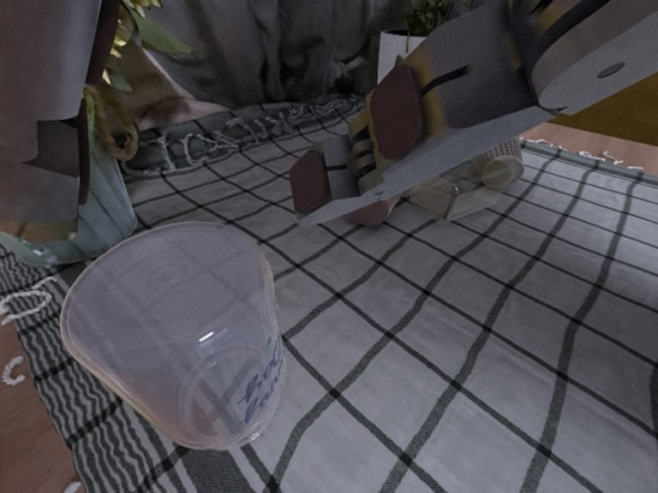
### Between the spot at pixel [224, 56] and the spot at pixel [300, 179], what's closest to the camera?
spot at pixel [300, 179]

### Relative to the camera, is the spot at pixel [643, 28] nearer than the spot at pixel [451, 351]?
Yes

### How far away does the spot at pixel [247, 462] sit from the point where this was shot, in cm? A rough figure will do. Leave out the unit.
16

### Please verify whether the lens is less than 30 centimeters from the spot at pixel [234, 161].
No

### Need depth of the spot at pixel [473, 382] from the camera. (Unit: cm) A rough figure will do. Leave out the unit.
20

